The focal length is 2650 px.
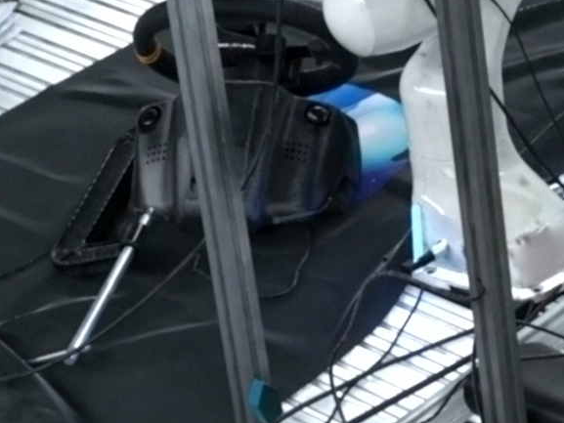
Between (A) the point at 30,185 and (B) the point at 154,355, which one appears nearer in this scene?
(B) the point at 154,355

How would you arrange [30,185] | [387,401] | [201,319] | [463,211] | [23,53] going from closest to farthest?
[463,211] < [387,401] < [201,319] < [30,185] < [23,53]

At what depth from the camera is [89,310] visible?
3.008 metres

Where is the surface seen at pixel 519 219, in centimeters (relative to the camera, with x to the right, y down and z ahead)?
(25.8, 0.9, 286.9)

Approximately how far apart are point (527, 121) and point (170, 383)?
0.635 metres

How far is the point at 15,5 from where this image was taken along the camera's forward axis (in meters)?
3.725

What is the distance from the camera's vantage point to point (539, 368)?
2.666m

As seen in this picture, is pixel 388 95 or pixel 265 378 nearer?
pixel 265 378

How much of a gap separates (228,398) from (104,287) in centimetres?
23.8

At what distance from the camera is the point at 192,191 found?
3.055 meters

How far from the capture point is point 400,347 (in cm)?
286.0

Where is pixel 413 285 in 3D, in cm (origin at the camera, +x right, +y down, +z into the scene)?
(14.8, 8.3, 296.3)

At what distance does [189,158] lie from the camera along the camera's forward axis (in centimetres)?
307.1

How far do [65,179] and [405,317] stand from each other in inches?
22.92

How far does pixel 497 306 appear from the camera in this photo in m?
2.512

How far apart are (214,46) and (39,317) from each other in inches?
26.72

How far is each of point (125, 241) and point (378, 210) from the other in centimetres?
30.5

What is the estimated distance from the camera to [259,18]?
9.978 ft

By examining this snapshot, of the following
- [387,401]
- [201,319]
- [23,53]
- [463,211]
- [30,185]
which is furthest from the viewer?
[23,53]

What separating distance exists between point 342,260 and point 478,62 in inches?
26.23

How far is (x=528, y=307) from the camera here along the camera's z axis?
112.58 inches

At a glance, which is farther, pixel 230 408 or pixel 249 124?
pixel 249 124

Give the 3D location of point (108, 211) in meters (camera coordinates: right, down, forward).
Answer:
(-0.206, 0.000, 3.164)
